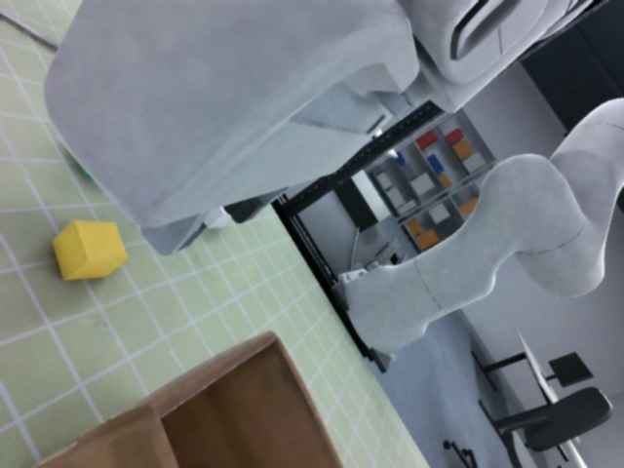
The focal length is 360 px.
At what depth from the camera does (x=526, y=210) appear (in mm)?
494

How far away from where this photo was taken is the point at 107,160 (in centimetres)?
7.3

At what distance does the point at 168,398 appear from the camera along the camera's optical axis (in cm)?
14.7

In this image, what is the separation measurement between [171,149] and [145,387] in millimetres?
273

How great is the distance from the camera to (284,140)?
0.337 feet

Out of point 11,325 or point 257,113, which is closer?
point 257,113

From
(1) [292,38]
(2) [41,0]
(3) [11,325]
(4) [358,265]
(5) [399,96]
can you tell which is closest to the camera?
(1) [292,38]

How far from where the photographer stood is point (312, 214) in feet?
2.808

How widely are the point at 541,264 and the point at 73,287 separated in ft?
1.941

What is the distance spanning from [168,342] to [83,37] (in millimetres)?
296

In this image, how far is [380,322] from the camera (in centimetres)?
60.8

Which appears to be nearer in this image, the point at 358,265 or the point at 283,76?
the point at 283,76

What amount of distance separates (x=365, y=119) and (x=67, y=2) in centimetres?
50.5

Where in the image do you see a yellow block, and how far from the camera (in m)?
[74, 249], 0.266 m

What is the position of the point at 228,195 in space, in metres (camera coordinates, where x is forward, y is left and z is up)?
(0.104, 0.024, 0.011)

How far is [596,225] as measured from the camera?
20.90 inches

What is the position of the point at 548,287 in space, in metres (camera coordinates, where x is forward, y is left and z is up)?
(0.564, -0.374, -0.084)

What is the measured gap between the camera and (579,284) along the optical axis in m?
0.538
